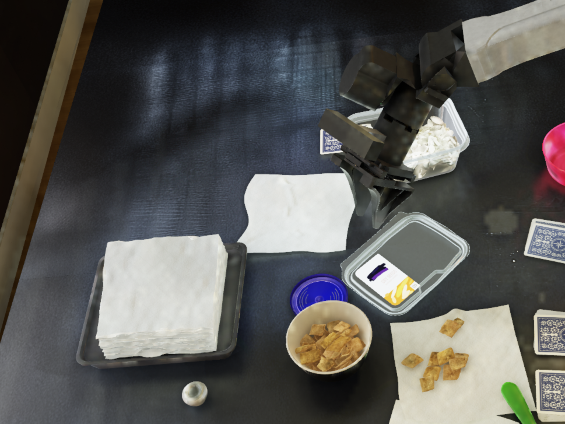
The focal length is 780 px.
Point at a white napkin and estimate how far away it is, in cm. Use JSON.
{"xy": [281, 218], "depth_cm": 124.0}
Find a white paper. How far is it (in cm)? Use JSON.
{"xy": [489, 336], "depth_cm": 104.7}
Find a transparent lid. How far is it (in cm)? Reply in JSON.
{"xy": [411, 253], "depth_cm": 115.1}
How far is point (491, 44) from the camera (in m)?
0.920
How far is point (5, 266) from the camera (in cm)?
223.2
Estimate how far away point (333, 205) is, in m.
1.239
